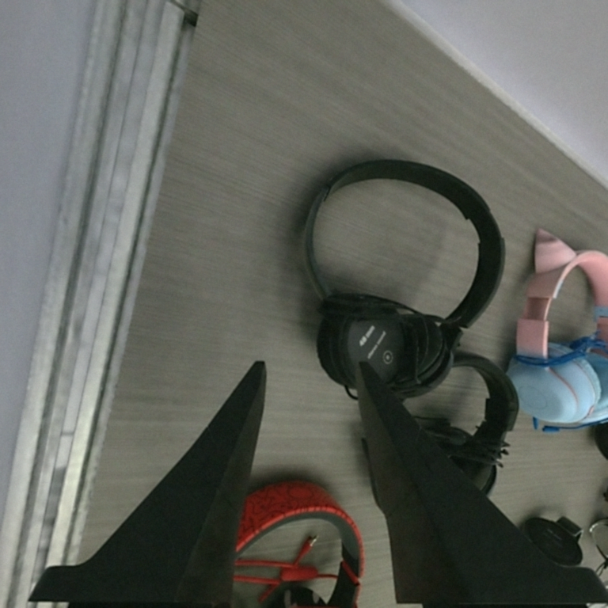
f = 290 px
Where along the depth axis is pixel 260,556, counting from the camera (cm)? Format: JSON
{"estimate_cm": 27.9}
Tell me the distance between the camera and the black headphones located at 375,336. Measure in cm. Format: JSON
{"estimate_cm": 20.6}
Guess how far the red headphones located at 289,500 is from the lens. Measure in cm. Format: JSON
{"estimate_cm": 24.2}
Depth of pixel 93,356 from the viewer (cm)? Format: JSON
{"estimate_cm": 19.8}
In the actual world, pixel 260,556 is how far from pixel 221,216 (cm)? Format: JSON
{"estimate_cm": 31.5}
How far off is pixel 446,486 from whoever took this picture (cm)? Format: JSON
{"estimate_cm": 7.0}
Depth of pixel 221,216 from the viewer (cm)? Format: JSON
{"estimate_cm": 20.1}
